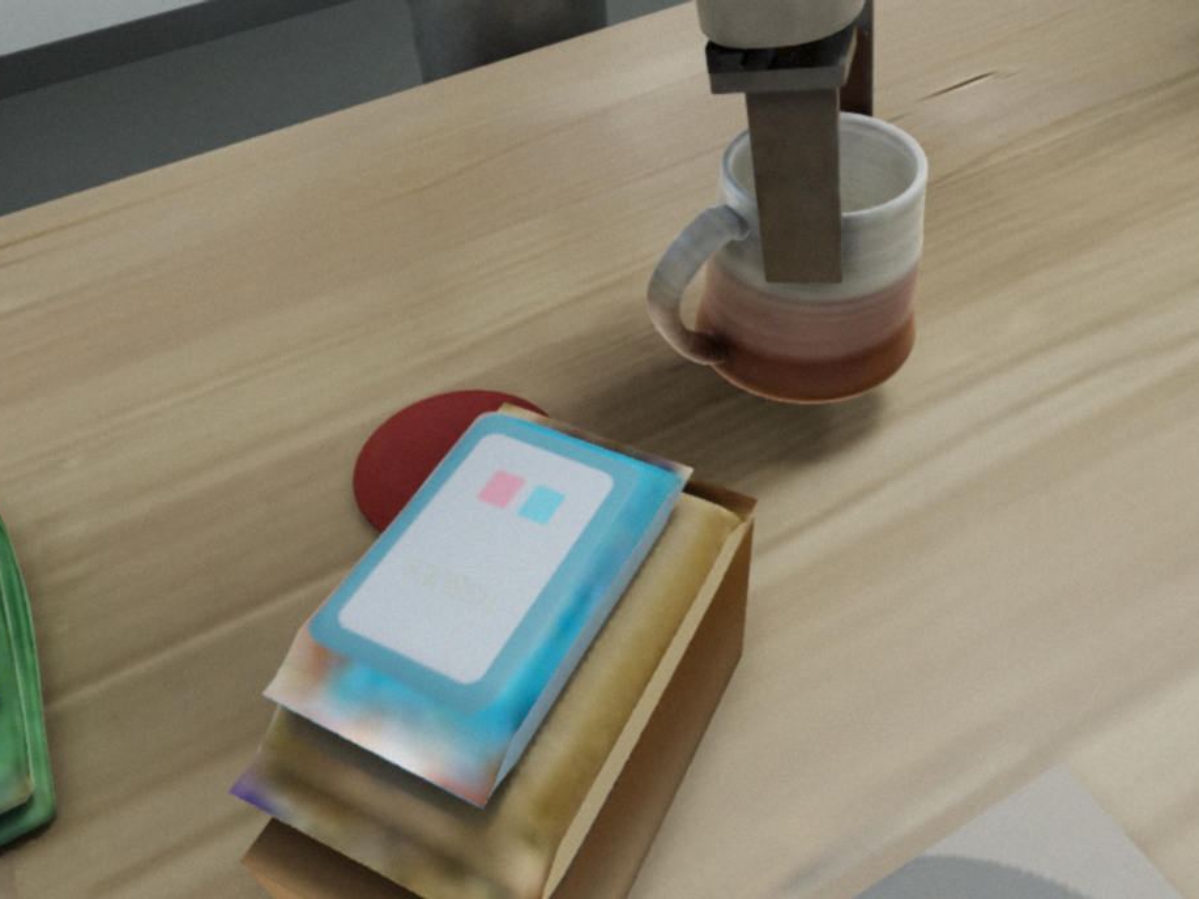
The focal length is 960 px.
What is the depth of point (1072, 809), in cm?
30.4
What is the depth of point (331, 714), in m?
0.201
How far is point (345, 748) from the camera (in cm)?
21.4
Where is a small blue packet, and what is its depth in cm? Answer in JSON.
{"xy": [538, 506], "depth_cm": 22.1}
